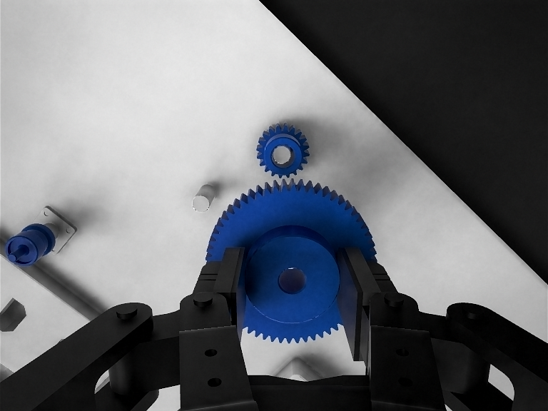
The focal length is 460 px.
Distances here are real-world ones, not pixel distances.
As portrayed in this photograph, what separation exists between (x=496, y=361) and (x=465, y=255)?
0.127m

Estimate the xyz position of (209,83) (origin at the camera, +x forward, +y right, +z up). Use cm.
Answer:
(19.8, -2.8, 5.2)

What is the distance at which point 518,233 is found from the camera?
224 mm

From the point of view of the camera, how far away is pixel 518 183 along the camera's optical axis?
217 mm

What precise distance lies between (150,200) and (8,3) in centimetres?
9.8

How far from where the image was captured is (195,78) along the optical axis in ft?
0.647

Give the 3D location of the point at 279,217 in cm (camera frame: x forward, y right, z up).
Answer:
(16.3, 0.2, -0.4)

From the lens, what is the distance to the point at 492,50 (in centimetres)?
20.0

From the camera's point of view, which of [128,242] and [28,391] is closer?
[28,391]

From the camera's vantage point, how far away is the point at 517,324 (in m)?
0.229

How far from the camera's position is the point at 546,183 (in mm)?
217

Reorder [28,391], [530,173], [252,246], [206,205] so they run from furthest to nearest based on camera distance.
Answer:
[530,173]
[206,205]
[252,246]
[28,391]

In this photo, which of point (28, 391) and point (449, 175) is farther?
point (449, 175)

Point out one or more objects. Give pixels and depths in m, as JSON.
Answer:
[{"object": "small blue gear", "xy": [297, 159], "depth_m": 0.186}, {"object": "large blue gear", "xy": [304, 245], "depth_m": 0.155}, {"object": "blue stepped cylinder", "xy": [19, 253], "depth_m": 0.187}]

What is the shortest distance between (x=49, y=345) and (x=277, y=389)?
0.584 ft

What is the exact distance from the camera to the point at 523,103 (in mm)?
206

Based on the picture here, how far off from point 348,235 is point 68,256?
137 mm

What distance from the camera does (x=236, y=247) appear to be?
0.158 meters
